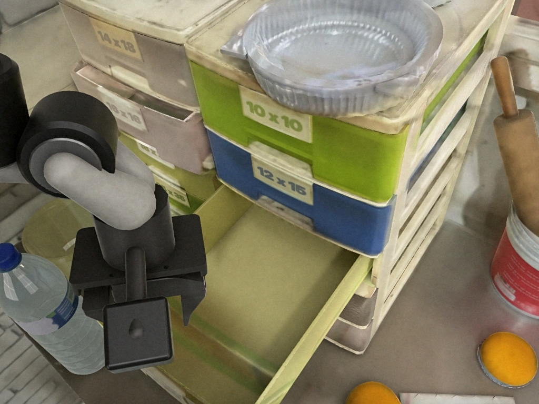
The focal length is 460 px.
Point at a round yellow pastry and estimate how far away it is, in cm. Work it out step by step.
Pixel: (510, 349)
Edge pixels: (490, 378), (526, 341)
Apparent span = √((526 − 490)² + (378 − 341)²) = 52 px
Actual span ≈ 8.1 cm
Depth = focal length × actual span ÷ apparent span = 460 × 8.1 ÷ 52 = 71.7 cm
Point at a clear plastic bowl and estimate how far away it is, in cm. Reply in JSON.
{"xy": [349, 38], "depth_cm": 45.3}
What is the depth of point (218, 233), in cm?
67.9
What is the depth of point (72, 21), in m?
0.63
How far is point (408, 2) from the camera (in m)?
0.43
